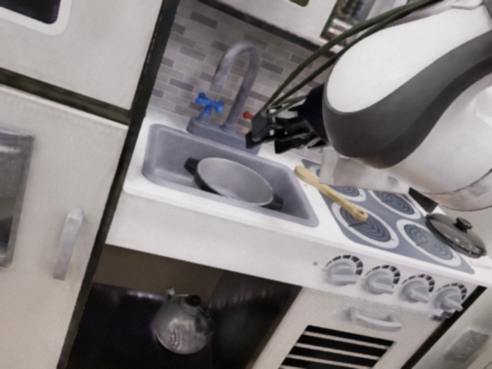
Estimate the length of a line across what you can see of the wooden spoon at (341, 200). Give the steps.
True size ~ 14.6 cm
Opposite edges: (295, 167), (366, 218)
Apparent size = sqrt((366 - 295)**2 + (218 - 167)**2) = 87 px
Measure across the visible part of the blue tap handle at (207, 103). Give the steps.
True size ~ 4.5 cm
Opposite edges: (196, 98), (222, 110)
Apparent size = sqrt((222 - 196)**2 + (110 - 98)**2) = 29 px
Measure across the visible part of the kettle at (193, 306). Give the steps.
True size ~ 3.8 cm
Opposite edges: (193, 295), (193, 314)
Apparent size = 314 - 295 = 19 px
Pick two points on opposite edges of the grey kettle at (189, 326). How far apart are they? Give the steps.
True size ~ 12.0 cm
Opposite edges: (156, 314), (211, 335)
Apparent size = sqrt((211 - 156)**2 + (335 - 314)**2) = 59 px
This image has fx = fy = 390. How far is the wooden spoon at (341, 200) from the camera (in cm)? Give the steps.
Distance = focal length * true size / apparent size = 390 * 14.6 / 87 = 65.4 cm
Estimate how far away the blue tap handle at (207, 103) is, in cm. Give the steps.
Distance = focal length * true size / apparent size = 390 * 4.5 / 29 = 60.5 cm
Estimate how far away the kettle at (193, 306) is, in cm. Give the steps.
Distance = focal length * true size / apparent size = 390 * 3.8 / 19 = 78.0 cm
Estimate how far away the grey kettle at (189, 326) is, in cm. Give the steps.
Distance = focal length * true size / apparent size = 390 * 12.0 / 59 = 79.3 cm
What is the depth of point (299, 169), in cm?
68.6
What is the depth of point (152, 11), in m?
0.37
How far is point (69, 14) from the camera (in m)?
0.36
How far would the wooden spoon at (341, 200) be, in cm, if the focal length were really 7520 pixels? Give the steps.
Distance = focal length * true size / apparent size = 7520 * 14.6 / 87 = 1262.0 cm
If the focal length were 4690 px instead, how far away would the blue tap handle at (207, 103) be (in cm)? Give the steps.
Distance = focal length * true size / apparent size = 4690 * 4.5 / 29 = 727.8 cm
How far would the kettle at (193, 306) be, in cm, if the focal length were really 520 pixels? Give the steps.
Distance = focal length * true size / apparent size = 520 * 3.8 / 19 = 104.0 cm
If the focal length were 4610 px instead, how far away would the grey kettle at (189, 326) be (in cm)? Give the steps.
Distance = focal length * true size / apparent size = 4610 * 12.0 / 59 = 937.6 cm
